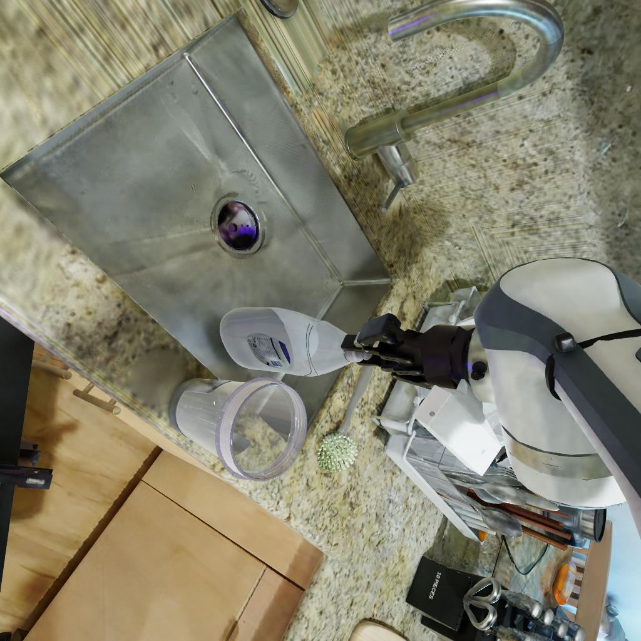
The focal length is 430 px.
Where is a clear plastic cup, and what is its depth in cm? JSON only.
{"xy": [276, 430], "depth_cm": 48.8}
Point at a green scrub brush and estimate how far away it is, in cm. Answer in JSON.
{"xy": [337, 442], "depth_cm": 70.7}
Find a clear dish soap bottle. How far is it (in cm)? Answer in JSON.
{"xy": [308, 355], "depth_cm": 58.4}
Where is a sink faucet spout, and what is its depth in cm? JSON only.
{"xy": [406, 25], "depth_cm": 43.7}
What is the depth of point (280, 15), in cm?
61.7
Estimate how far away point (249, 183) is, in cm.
78.3
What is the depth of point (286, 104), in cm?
66.4
